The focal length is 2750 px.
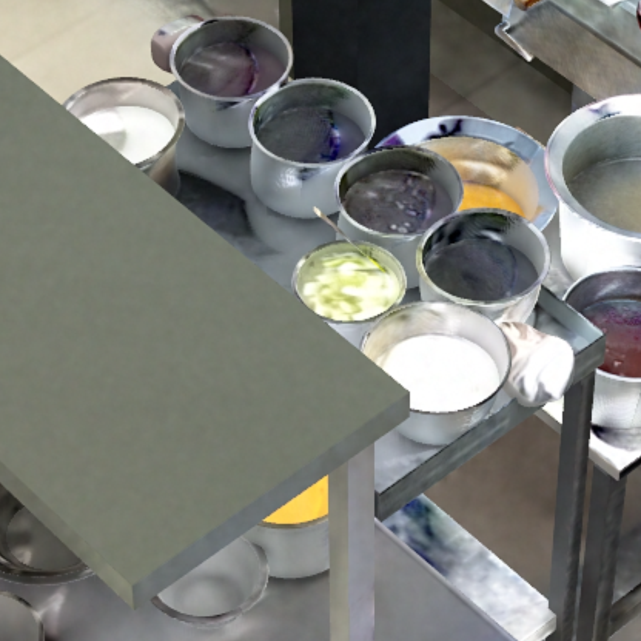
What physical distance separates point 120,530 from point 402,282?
110.8 centimetres

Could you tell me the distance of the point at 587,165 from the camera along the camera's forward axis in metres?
3.856

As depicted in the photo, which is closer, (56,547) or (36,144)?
(36,144)

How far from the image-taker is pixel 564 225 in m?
3.767

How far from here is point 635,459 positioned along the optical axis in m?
3.613

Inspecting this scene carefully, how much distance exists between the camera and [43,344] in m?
2.415

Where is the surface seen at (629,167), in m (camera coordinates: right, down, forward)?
(0.434, -0.215, 3.860)

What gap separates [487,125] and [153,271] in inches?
56.08

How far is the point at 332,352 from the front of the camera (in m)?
2.404

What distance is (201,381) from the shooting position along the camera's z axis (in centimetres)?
238.3

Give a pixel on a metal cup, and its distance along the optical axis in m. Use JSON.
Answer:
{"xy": [282, 133], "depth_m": 3.545}

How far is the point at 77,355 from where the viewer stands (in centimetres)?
240.6

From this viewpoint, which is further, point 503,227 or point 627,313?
point 627,313

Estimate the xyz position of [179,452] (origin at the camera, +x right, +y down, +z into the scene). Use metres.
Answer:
(-0.120, 0.112, 2.330)

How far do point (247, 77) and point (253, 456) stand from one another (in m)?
1.355

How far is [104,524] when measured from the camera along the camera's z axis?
227.9 centimetres

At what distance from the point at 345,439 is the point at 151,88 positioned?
1266 mm

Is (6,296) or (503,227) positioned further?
(503,227)
